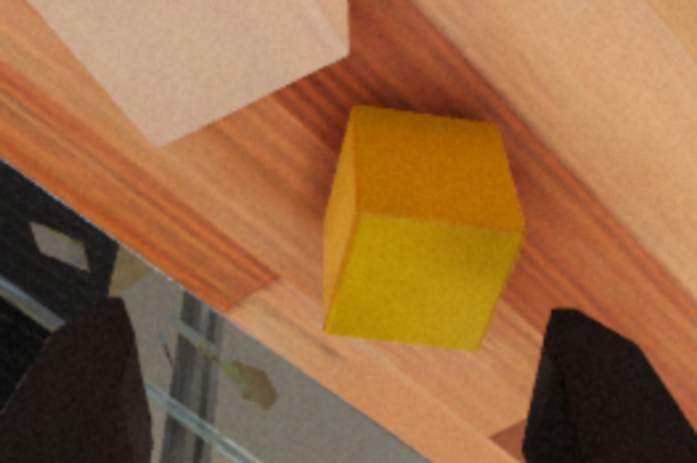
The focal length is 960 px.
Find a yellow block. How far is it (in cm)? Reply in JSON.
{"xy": [451, 194], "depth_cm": 15.6}
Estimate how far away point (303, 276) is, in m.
0.199
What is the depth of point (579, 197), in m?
0.186
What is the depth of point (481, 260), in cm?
15.5
